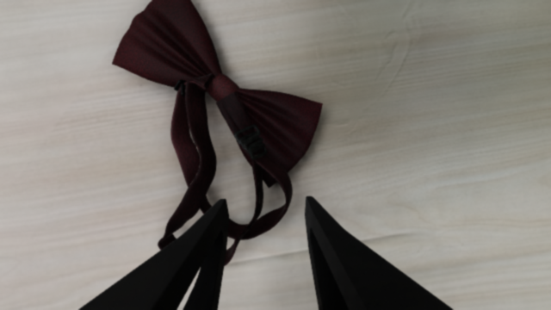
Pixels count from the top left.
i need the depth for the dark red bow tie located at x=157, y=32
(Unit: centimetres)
12.1 centimetres.
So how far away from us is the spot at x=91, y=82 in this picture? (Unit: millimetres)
136 millimetres.
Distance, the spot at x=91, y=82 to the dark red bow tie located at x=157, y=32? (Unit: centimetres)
5.6 centimetres.
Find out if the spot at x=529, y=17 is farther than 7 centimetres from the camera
Yes.
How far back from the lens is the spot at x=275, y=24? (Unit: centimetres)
13.3 centimetres.
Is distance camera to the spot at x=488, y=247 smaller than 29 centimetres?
Yes.
